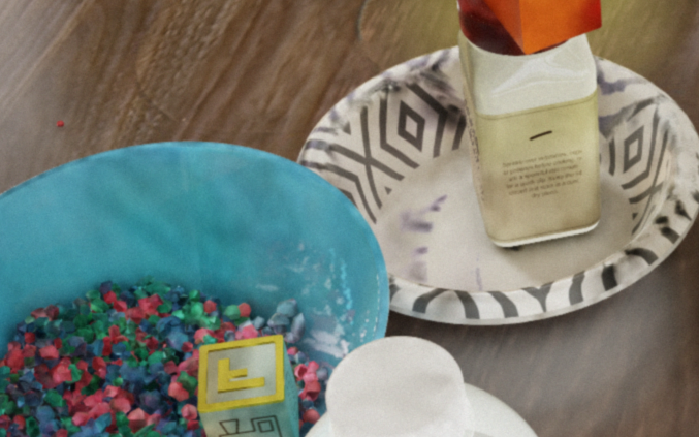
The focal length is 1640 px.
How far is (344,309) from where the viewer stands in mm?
572

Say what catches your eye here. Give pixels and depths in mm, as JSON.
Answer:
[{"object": "seasoning bottle", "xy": [531, 168], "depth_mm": 599}]

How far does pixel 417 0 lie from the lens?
758 mm

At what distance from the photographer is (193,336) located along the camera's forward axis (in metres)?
0.610

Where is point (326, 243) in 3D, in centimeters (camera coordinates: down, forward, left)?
(0.9, 58.1, 0.8)

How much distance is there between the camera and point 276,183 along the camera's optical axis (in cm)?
59.4

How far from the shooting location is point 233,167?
0.601m

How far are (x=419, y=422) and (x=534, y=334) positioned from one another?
0.911 feet

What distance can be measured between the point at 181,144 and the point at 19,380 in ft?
0.340

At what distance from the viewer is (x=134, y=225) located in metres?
0.617

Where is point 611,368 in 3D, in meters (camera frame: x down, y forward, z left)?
(0.054, 0.586, -0.094)

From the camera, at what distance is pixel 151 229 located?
617mm

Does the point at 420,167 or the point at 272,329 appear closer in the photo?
the point at 272,329

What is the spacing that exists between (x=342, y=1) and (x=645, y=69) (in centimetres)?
15.1

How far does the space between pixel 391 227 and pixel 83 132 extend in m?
0.162

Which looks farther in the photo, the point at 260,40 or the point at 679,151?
the point at 260,40

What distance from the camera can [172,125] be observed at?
0.721 meters

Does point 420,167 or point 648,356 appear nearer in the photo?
point 648,356
